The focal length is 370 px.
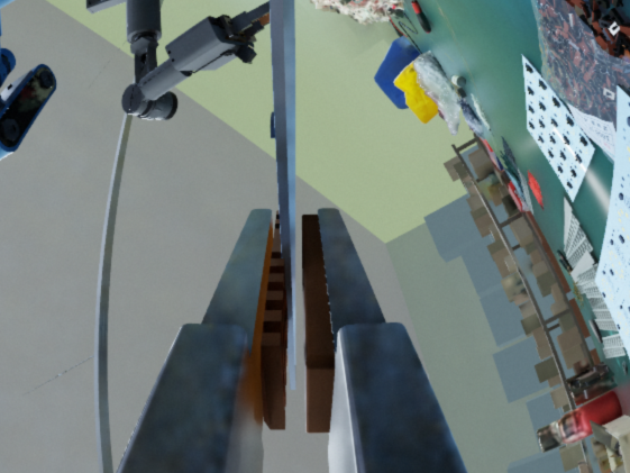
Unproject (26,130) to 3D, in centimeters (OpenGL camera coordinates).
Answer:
(-31.4, 11.5, -30.6)

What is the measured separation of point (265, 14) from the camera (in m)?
0.458

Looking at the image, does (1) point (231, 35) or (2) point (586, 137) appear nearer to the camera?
(2) point (586, 137)

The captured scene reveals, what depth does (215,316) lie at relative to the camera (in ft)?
0.137

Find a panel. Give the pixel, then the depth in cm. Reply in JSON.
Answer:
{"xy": [283, 60], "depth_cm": 3.4}

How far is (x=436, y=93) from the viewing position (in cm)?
128.9

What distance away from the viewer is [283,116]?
38 millimetres

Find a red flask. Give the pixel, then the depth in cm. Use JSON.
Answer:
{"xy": [602, 410], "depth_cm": 68.2}

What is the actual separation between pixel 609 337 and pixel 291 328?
0.893 meters

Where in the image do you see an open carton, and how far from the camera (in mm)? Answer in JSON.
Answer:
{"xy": [622, 446], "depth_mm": 455}

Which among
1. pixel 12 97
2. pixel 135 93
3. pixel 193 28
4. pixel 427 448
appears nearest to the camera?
pixel 427 448

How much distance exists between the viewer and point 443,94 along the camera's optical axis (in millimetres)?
1266

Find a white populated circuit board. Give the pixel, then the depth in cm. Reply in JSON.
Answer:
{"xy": [541, 121], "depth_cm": 50.2}

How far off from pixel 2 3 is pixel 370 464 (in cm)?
33.4

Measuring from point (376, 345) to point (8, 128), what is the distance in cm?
41.7

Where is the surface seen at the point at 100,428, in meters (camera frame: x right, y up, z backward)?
(-0.556, -0.508, -0.766)

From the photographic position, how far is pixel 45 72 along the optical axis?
33.7 cm

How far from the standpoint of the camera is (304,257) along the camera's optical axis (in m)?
0.055

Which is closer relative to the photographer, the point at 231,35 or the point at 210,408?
the point at 210,408

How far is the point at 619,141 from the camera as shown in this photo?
0.405 ft

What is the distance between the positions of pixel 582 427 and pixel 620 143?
0.963 meters
